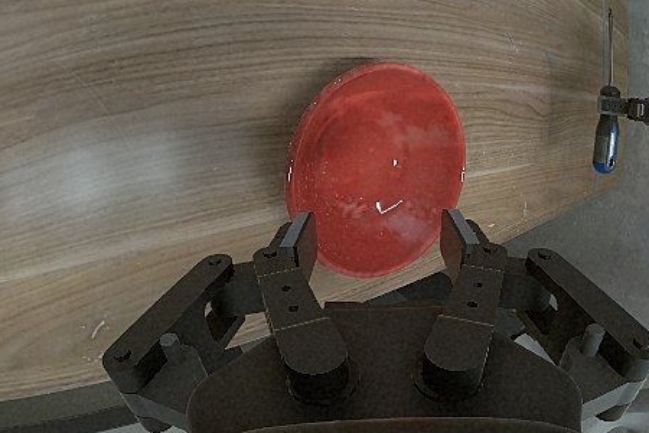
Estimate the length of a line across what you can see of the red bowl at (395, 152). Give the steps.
True size: about 16.1 cm
Edges: (374, 62), (374, 278)
Size in pixels = 278 - 62 = 216 px
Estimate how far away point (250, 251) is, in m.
0.261
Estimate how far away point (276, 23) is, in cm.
22.5
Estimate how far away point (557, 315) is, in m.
0.090
